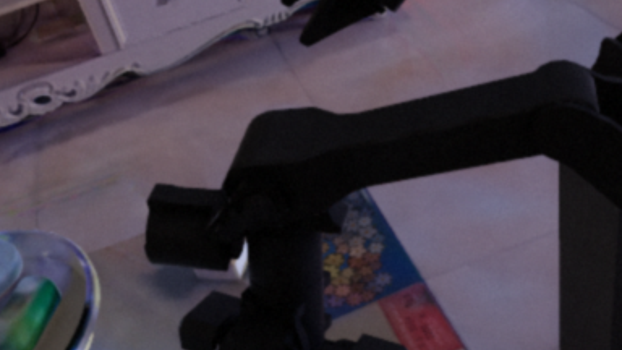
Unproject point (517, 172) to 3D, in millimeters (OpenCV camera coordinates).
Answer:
(439, -4, 1585)

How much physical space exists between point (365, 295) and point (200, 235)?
0.285 m

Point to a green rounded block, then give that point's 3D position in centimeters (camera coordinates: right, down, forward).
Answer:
(26, 323), at (-28.0, 14.6, 69.2)

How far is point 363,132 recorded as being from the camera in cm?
45.7

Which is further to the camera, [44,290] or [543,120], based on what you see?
[44,290]

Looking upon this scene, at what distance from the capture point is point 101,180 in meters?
1.916

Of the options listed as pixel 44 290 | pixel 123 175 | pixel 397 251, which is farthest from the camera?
pixel 123 175

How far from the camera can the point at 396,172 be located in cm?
45.6

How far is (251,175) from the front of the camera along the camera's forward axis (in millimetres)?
466

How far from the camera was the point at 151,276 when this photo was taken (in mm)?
855

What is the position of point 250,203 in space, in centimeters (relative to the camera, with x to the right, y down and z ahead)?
(-4.0, 1.8, 46.5)

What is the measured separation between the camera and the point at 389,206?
1586mm

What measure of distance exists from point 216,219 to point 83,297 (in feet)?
1.115

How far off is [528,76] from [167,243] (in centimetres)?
27.4

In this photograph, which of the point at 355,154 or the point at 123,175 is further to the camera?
the point at 123,175

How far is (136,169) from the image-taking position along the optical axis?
6.305 feet

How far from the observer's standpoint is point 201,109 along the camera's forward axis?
2.095m

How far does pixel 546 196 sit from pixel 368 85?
25.73 inches
